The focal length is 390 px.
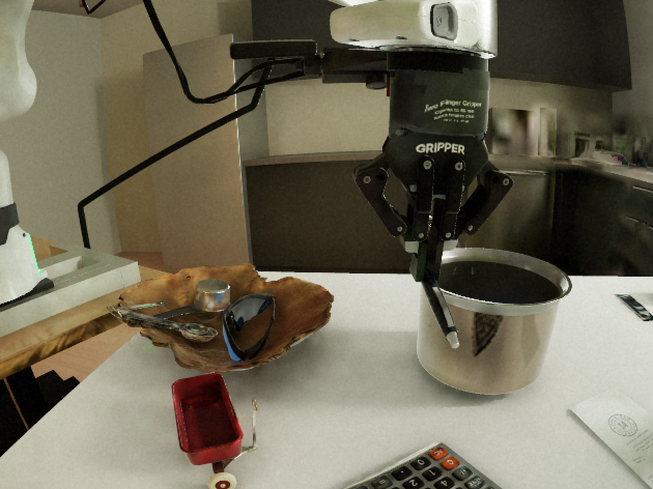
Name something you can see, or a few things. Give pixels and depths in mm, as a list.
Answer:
- pen (447,328): 261 mm
- spoon (201,329): 462 mm
- metal measuring cup (204,292): 496 mm
- white paper sheet (651,446): 231 mm
- sunglasses (232,323): 449 mm

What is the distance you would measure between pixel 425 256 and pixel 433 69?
147 millimetres

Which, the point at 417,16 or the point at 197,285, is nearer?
the point at 417,16

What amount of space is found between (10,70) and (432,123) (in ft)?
1.95

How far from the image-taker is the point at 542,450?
0.866 ft

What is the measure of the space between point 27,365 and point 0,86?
0.41 metres

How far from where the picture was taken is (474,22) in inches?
7.99

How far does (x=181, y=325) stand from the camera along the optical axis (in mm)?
446

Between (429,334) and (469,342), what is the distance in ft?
0.16

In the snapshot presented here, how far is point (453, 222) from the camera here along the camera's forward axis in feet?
0.97

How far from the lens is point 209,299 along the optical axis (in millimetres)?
498

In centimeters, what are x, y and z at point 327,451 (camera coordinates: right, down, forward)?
(0.2, 17.1, 29.0)

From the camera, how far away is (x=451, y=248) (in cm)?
31.0

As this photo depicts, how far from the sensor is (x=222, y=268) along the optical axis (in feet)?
1.97

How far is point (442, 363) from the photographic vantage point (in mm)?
354

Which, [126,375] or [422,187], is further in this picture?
[126,375]

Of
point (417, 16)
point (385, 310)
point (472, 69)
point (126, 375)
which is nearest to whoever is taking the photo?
point (417, 16)

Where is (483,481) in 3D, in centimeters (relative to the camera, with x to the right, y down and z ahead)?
(11.7, 16.8, 22.7)
